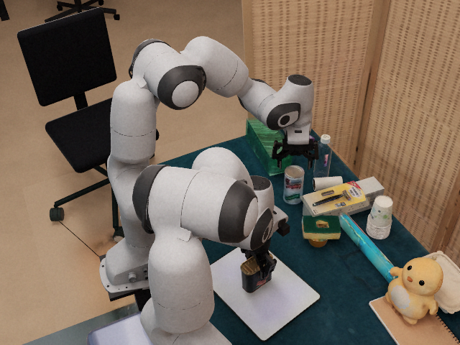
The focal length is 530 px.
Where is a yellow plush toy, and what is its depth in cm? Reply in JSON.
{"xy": [425, 273], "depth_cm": 137.5}
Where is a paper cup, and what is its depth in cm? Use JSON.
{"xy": [384, 205], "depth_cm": 161.9}
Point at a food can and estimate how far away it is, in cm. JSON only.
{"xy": [292, 190], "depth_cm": 177.4}
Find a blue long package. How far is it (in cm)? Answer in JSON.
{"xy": [356, 233], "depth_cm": 165.6}
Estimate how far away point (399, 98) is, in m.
2.045
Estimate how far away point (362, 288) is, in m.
1.554
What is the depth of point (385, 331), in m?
1.447
